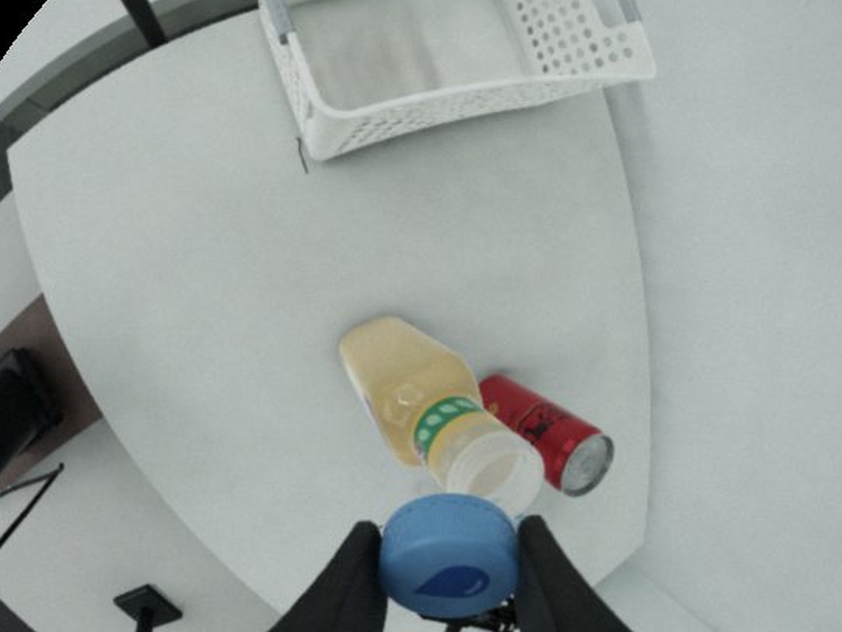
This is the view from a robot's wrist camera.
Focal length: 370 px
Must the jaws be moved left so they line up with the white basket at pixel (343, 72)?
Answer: yes
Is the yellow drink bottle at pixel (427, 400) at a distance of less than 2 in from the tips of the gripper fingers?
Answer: no
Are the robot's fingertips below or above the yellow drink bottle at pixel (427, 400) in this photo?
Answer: below
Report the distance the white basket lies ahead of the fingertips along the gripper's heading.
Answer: 9 in
